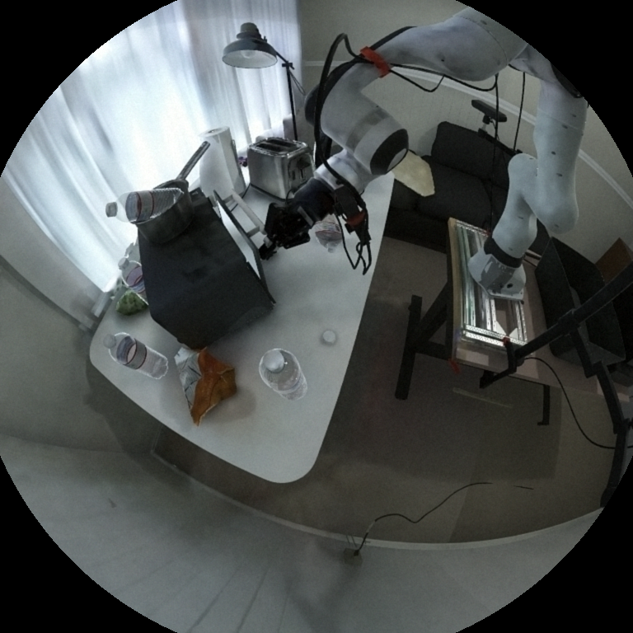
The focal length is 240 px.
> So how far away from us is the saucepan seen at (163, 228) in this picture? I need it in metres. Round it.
0.39 meters
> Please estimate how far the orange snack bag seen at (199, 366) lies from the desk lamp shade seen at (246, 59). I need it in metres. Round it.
1.14 meters
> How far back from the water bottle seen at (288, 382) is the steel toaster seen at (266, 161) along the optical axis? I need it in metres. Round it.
0.32 meters
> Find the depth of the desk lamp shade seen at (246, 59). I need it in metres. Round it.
0.52 meters
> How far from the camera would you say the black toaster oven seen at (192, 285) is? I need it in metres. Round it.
0.37 meters
